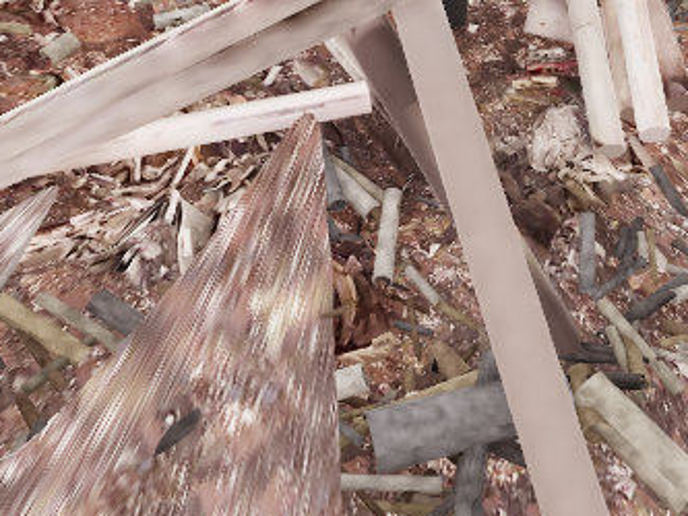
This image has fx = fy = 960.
does the camera sit more than 20 ft from the long pinkish-white pole at (643, 44)
no
What is the true 3D distance from pixel (589, 358) to pixel (358, 19)?
2.7 ft
Kindly provide the distance between the long pinkish-white pole at (643, 44) and pixel (534, 195).
1.5 ft
Quick one: depth of pixel (587, 217)?
6.7 ft
